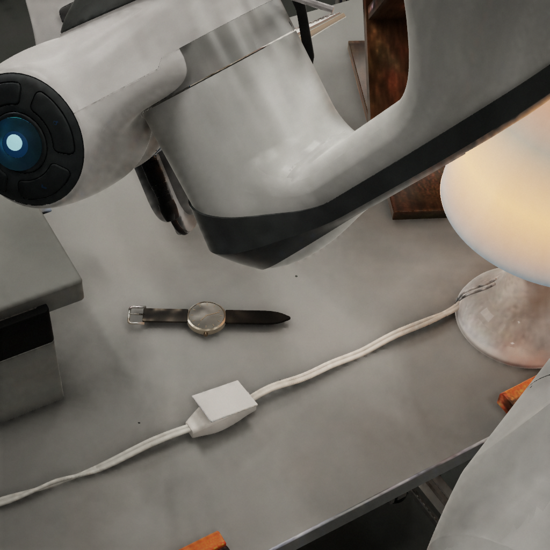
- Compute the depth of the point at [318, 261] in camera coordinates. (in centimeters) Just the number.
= 95.4
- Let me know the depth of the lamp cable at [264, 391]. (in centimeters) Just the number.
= 83.1
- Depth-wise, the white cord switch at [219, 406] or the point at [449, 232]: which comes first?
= white cord switch at [219, 406]
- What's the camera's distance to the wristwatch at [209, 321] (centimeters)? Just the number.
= 88.5
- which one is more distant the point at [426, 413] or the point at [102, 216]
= point at [102, 216]
